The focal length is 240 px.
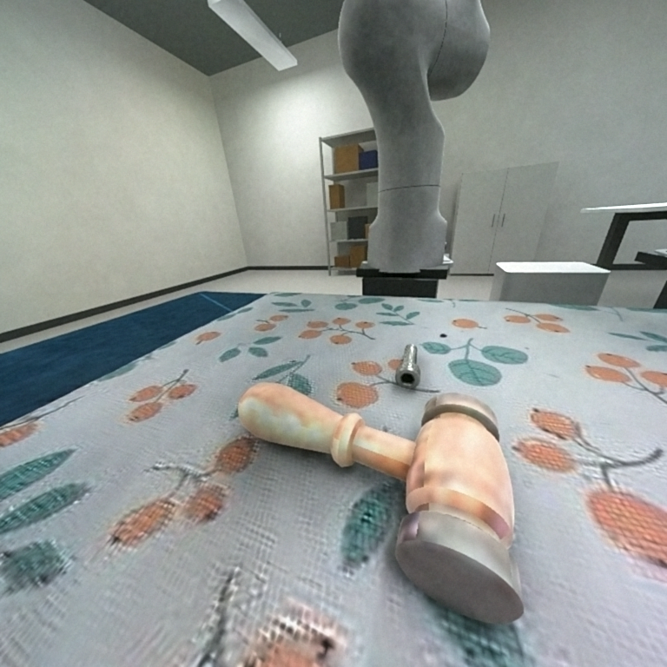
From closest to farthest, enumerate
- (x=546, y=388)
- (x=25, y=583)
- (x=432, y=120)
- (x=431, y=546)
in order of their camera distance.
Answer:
1. (x=431, y=546)
2. (x=25, y=583)
3. (x=546, y=388)
4. (x=432, y=120)

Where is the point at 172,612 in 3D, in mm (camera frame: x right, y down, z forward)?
(-49, 84, 73)

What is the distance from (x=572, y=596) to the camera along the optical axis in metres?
0.070

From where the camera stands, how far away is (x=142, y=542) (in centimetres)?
9.0

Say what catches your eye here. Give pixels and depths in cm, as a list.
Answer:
- silver bolt (405, 379): 16.0 cm
- wooden toy hammer (439, 536): 6.2 cm

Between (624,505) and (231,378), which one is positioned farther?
(231,378)

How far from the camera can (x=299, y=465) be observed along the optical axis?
115mm

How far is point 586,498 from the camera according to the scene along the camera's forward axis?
0.094 meters

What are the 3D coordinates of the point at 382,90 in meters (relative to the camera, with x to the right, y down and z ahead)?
(0.072, -0.356, 0.355)

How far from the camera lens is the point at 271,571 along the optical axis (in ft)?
0.263

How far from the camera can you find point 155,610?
0.074m

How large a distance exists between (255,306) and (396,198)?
0.995ft

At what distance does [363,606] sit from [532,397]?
5.59 inches

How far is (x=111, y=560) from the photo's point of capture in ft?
0.280

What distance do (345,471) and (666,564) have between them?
10.5 centimetres

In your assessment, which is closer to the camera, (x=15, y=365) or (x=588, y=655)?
(x=588, y=655)

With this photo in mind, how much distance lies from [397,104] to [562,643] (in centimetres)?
51.7

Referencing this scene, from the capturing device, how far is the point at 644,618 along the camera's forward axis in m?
0.065
